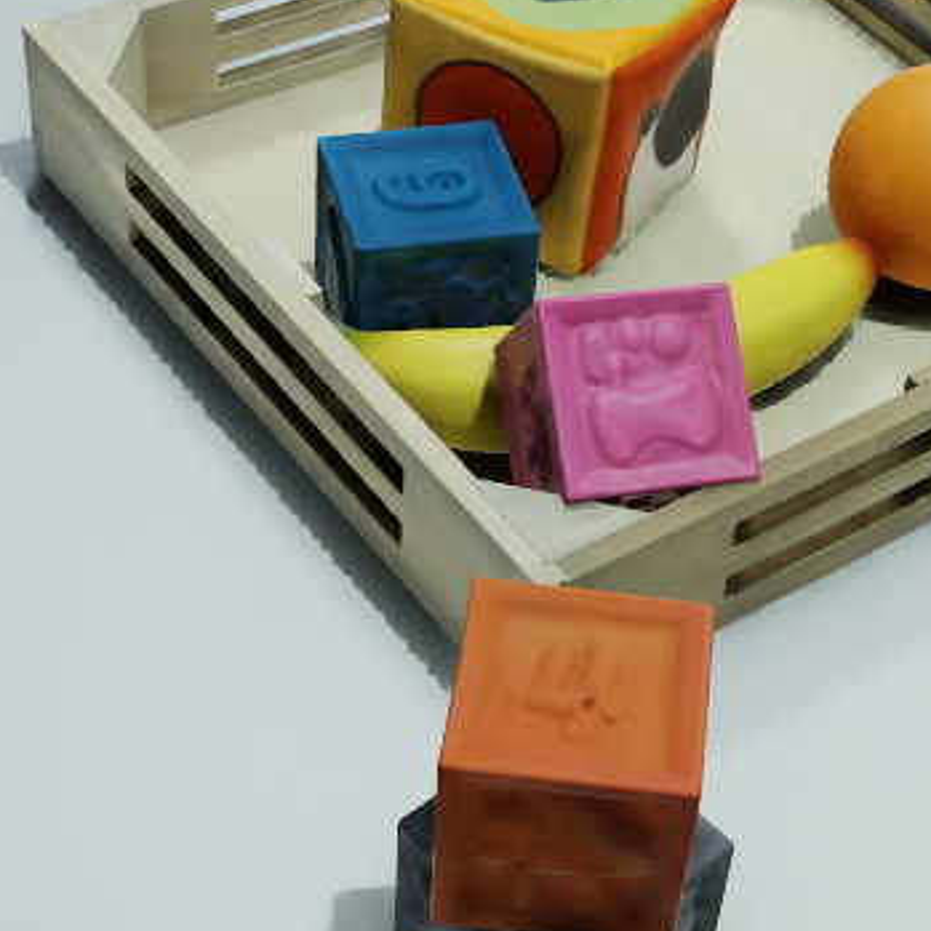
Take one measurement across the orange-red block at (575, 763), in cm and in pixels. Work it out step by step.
Actual size: about 5.3 cm
Edge pixels: (440, 748), (703, 778)
Size in pixels = sqrt((703 - 440)^2 + (778 - 748)^2) = 265 px
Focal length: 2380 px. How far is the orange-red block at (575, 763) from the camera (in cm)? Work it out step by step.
Distance = focal length * actual size / size in pixels = 2380 * 5.3 / 265 = 47.6 cm
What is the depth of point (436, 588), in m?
0.637
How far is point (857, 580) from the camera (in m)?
0.677
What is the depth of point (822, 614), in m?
0.665
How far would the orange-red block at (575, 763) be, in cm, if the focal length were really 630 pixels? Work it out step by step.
Distance = focal length * actual size / size in pixels = 630 * 5.3 / 265 = 12.6 cm
